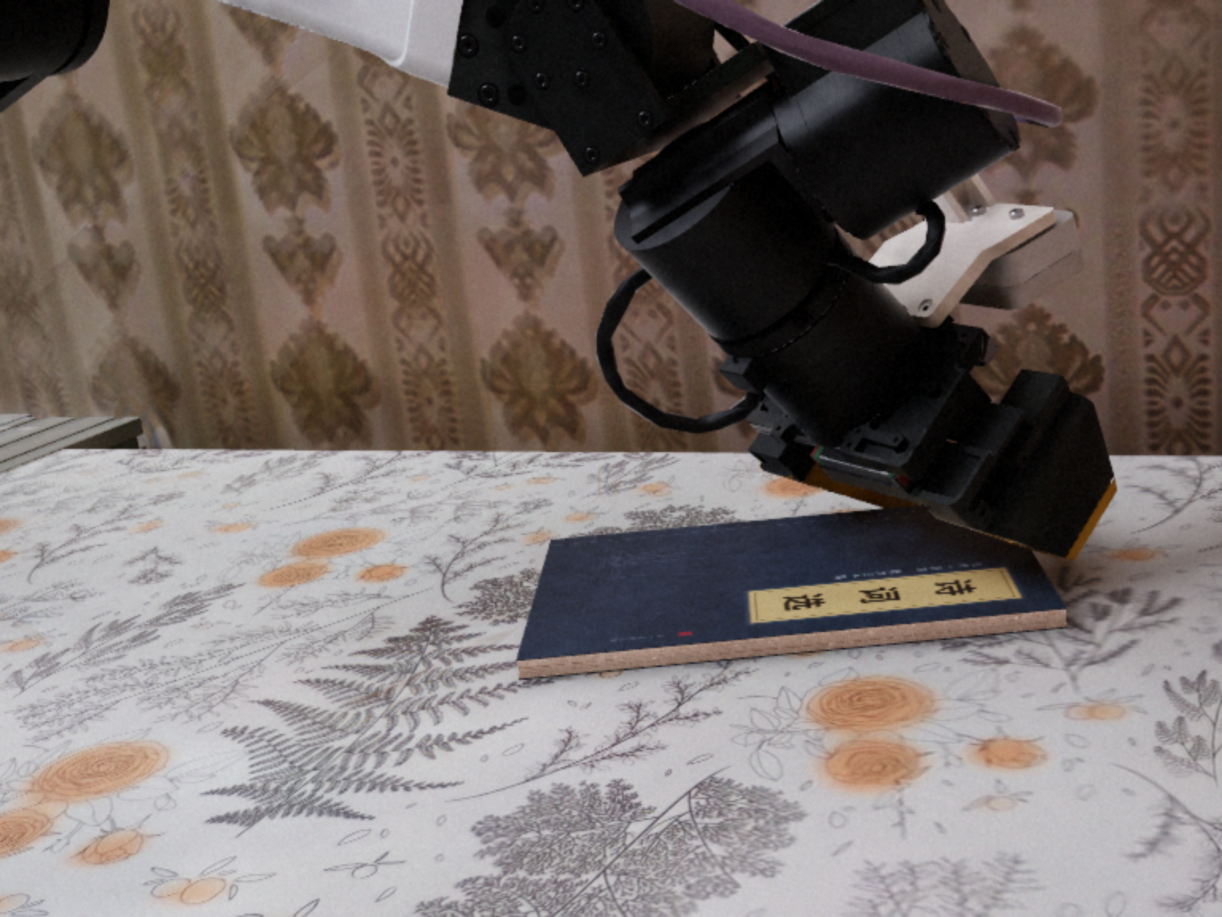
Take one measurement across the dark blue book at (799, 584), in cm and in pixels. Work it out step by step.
Physical size ~ 18.4 cm
Opposite edges: (530, 610), (1038, 562)
Size in the image = sqrt((1038 - 530)**2 + (610 - 562)**2) = 510 px
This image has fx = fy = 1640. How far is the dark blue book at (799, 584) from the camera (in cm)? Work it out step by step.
Depth = focal length * physical size / size in the image = 1640 * 18.4 / 510 = 59.2 cm
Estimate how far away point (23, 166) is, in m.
0.997
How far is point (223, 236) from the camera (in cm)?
96.7
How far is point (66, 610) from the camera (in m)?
0.658
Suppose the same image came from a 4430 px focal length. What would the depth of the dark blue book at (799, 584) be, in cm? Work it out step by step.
Depth = focal length * physical size / size in the image = 4430 * 18.4 / 510 = 159.8 cm
